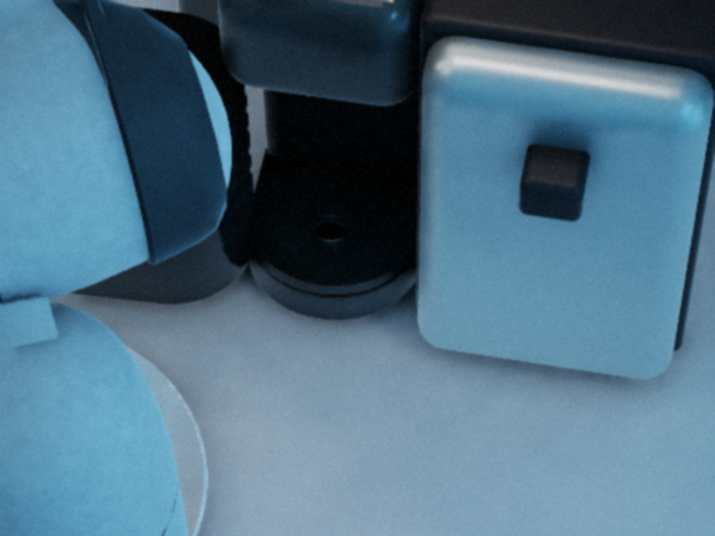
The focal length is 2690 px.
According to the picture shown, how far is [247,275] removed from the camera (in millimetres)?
1848

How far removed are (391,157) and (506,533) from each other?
283 mm

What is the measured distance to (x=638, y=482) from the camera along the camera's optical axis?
175.3cm

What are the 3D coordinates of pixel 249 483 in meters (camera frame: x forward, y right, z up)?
(1.755, -0.071, -0.141)

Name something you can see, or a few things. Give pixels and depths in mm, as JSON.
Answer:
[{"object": "drip tray", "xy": [279, 221], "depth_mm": 1830}]

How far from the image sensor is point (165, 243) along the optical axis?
1.099m

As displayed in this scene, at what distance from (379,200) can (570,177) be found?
0.300 meters

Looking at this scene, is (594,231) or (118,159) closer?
(118,159)

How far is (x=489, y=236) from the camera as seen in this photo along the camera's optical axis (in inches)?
65.60

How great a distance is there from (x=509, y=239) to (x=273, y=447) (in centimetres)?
22.8

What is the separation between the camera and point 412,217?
1.836 metres

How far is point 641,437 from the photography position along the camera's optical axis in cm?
177.2

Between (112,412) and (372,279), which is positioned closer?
(112,412)

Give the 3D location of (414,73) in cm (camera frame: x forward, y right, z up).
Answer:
(162.4, 3.4, 11.7)

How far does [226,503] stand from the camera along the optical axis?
1.747 m

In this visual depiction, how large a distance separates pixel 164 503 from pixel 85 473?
2.85 inches

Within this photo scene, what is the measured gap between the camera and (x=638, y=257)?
1.655 metres

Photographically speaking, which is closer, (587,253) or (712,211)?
(587,253)
